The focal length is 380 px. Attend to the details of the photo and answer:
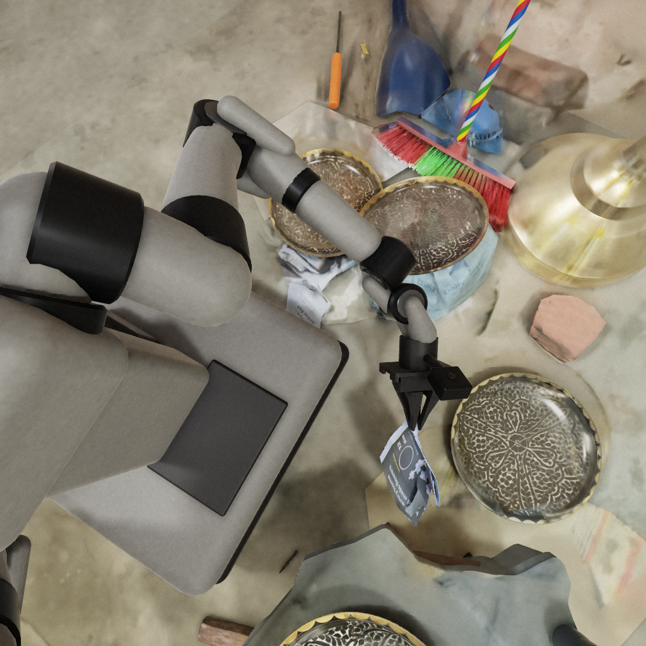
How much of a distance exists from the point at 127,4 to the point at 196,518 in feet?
4.42

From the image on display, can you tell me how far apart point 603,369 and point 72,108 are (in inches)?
56.76

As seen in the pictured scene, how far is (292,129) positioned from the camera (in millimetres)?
952

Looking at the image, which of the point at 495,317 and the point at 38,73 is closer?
the point at 495,317

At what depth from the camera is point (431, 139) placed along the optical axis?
837mm

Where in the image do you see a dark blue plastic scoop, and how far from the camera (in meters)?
(405, 55), 0.943 meters

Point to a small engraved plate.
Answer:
(523,426)

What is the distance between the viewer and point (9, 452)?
24.3 cm

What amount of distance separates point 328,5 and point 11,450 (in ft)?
4.10

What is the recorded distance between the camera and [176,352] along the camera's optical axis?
0.57 metres

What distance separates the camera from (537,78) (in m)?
0.89

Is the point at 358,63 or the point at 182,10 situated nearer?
the point at 358,63

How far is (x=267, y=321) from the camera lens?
649mm

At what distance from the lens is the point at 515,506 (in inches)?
28.67

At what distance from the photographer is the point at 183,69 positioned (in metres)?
1.01

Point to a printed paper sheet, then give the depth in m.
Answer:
(405, 480), 0.624 m

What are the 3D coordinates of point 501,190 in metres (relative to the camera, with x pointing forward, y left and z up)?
(0.820, -0.386, 0.287)

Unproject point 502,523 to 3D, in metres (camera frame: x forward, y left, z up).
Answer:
(0.747, -0.355, -0.396)

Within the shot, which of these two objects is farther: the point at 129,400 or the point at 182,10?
the point at 182,10

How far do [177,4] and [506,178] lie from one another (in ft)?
3.35
